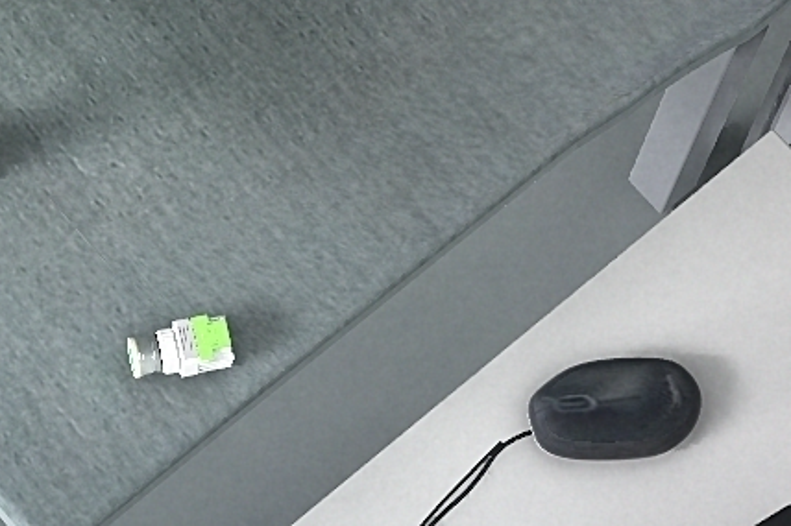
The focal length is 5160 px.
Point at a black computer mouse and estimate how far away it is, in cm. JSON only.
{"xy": [608, 425], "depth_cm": 338.5}
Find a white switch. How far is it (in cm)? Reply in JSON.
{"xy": [207, 340], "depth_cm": 326.4}
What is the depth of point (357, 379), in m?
4.060
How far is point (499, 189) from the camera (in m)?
3.348
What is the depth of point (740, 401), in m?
3.428
